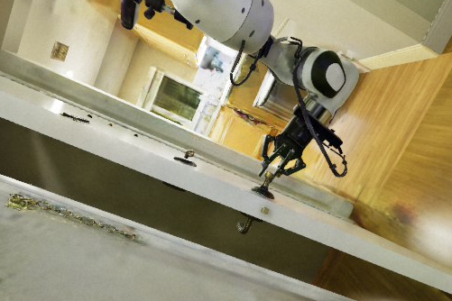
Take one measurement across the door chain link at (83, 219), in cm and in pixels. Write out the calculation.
Actual size ~ 21.5 cm
Edge pixels: (10, 194), (135, 237)
Size in the image = sqrt((135 - 10)**2 + (237 - 194)**2) = 132 px
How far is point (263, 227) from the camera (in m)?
1.738
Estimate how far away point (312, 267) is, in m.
1.844
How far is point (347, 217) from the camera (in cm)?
178.7
